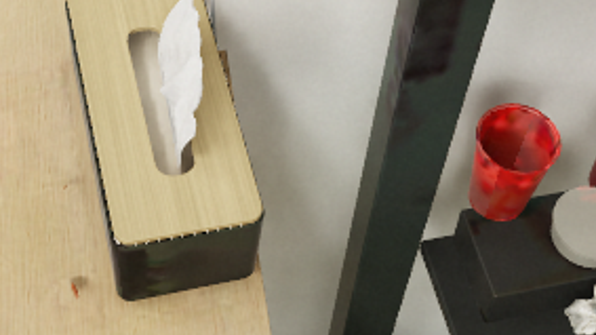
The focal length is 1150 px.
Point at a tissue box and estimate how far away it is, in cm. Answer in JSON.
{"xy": [100, 47], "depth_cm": 84.2}
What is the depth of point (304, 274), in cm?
130.1
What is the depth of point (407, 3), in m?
0.822
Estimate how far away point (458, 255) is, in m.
1.070
